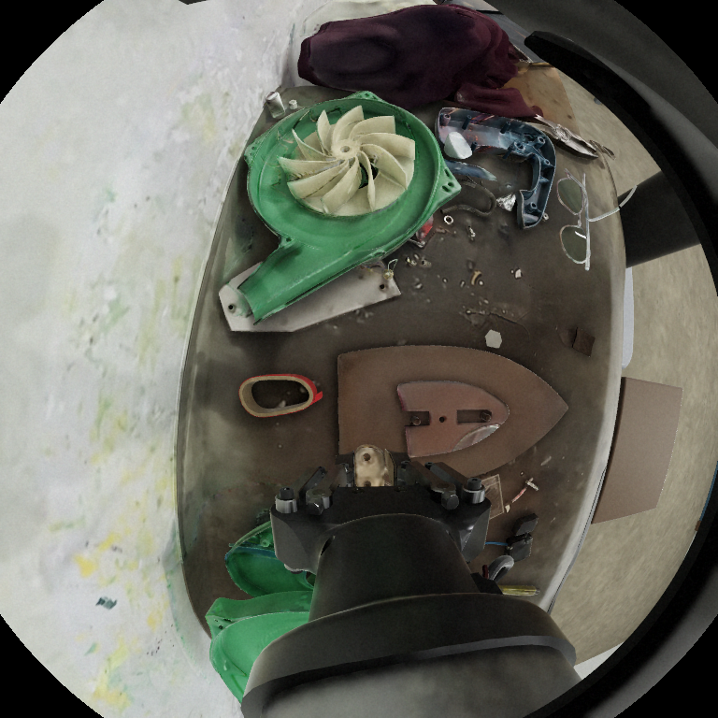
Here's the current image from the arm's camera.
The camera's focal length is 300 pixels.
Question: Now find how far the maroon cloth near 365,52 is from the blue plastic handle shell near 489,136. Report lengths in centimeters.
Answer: 18.5 cm

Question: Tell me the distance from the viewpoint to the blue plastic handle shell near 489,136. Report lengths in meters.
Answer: About 0.289 m from the camera.

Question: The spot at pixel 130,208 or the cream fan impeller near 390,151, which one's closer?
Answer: That's the spot at pixel 130,208.

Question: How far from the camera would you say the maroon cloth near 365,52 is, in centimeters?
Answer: It's roughly 22.0 cm from the lens.

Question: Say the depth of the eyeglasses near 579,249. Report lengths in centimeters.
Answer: The camera is 28.3 cm from the eyeglasses near 579,249.

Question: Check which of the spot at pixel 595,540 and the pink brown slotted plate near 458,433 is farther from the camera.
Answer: It's the spot at pixel 595,540.

